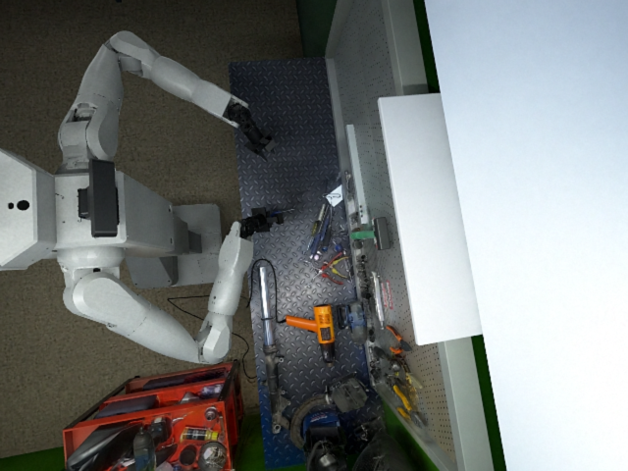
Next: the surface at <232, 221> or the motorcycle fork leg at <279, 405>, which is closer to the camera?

The motorcycle fork leg at <279, 405>, I think.

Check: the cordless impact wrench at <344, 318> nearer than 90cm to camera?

no

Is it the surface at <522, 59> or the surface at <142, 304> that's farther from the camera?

Probably the surface at <142, 304>.

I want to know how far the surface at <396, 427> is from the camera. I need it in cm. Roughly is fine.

Depth: 130cm.

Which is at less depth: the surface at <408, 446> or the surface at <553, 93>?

The nearer one is the surface at <553, 93>.

